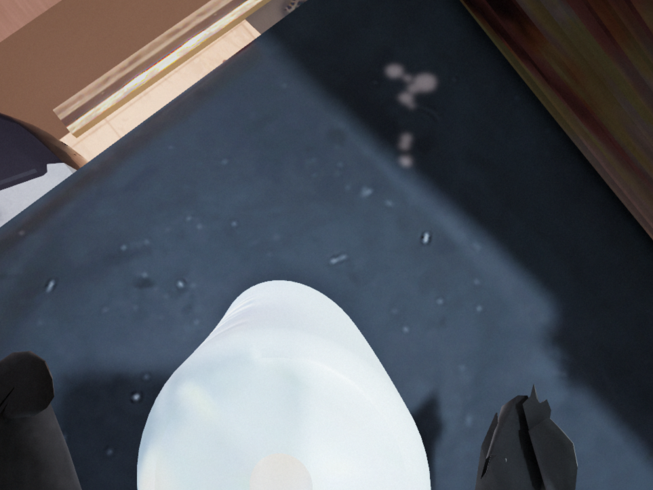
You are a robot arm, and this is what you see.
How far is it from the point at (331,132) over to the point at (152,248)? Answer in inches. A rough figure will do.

approx. 3 in

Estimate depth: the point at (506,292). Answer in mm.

approx. 194 mm

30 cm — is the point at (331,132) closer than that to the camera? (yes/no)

yes

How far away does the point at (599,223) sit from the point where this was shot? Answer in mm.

approx. 198 mm

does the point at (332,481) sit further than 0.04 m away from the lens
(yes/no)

yes

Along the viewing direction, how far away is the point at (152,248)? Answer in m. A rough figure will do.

approx. 0.20 m

